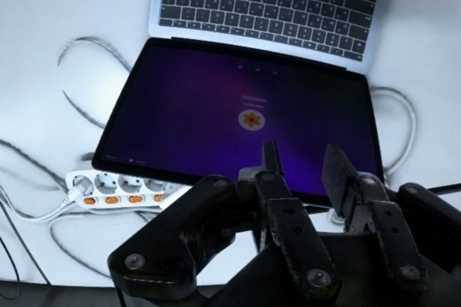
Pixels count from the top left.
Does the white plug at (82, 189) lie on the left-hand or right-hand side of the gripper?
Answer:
Left
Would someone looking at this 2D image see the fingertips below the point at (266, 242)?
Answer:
No
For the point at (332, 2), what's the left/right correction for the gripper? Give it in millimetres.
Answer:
Right by 83mm
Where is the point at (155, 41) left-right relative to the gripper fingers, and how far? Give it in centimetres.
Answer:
Left by 14.8cm
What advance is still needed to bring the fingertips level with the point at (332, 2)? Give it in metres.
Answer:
About 0.267m
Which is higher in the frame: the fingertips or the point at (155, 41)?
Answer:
The point at (155, 41)
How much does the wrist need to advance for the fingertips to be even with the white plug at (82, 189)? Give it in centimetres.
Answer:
About 22.4cm
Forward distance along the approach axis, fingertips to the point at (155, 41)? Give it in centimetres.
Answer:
About 27.1cm
